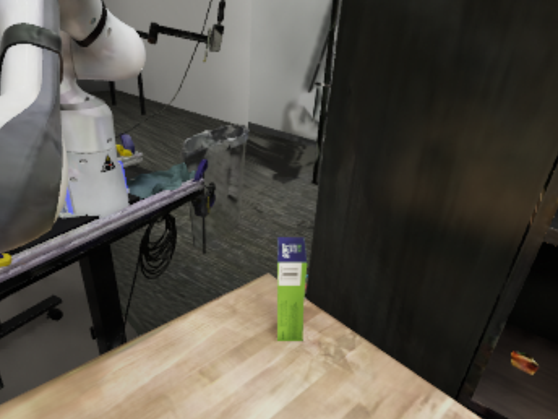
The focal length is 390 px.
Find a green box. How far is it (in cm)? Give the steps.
Pixel: (296, 298)
Endpoints: (291, 237), (291, 341)
Apparent size = 341 − 237 = 104 px
Real size ≈ 14.1 cm
Distance = focal length × real size / apparent size = 390 × 14.1 / 104 = 52.9 cm
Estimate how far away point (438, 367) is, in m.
0.793
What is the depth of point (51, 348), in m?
1.703
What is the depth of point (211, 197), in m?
1.241
